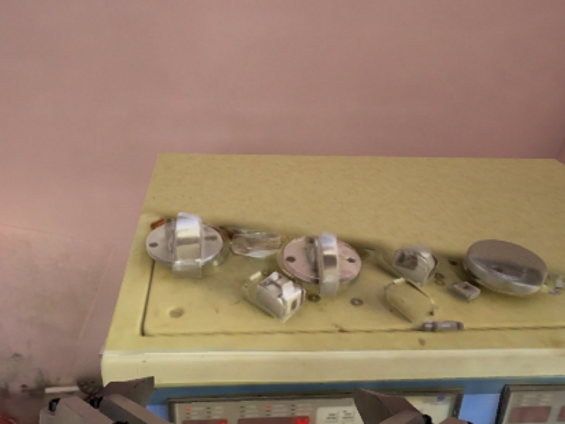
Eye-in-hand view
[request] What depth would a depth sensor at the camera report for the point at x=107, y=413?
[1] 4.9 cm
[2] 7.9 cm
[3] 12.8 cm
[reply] [3]
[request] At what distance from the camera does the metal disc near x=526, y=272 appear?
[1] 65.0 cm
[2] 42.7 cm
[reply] [2]
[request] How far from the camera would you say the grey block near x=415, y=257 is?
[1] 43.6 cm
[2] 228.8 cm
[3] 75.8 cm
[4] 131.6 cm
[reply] [1]
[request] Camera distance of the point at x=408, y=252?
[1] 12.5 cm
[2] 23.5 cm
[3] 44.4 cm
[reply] [3]
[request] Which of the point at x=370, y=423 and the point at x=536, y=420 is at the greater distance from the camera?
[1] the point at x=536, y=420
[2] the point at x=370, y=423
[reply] [1]
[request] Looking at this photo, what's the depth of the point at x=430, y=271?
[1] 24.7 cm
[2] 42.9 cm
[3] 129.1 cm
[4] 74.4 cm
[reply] [2]
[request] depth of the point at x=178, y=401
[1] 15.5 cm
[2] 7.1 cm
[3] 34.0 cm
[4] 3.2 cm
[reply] [3]
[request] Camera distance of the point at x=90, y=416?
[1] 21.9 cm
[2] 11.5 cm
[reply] [2]
